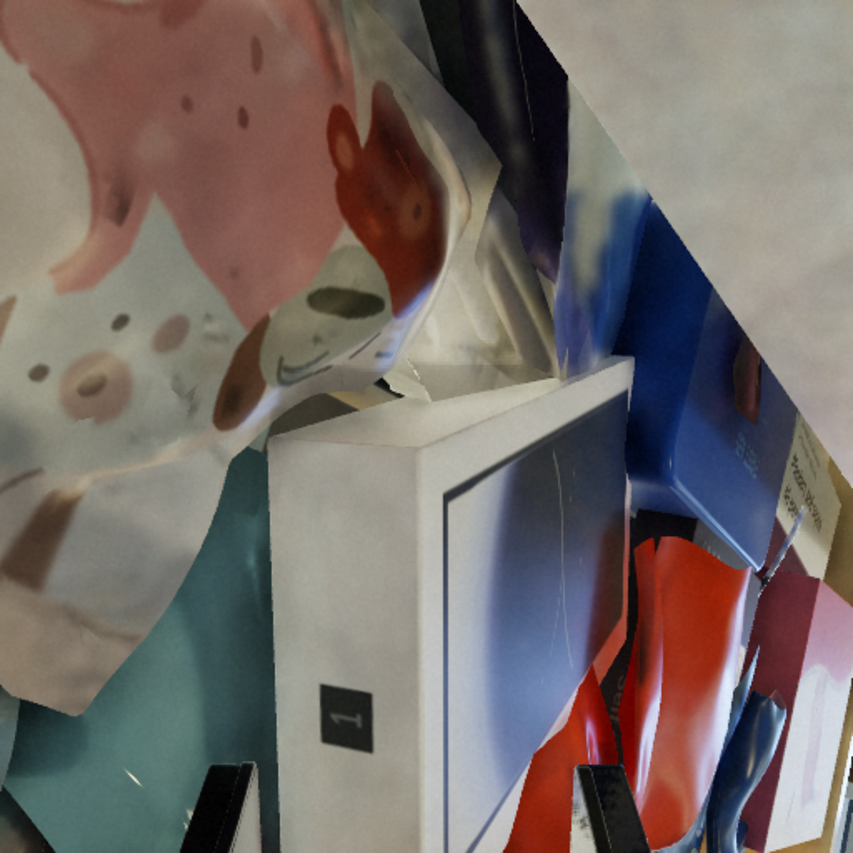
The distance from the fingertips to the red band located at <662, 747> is sixteen centimetres.
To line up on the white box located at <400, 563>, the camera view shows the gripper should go up.
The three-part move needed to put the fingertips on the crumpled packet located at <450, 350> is one centimetre right, six centimetres up and eight centimetres forward.
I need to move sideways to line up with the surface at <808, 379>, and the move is eleven centimetres right.
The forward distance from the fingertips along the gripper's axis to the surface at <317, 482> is two centimetres.
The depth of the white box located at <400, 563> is sixteen centimetres.
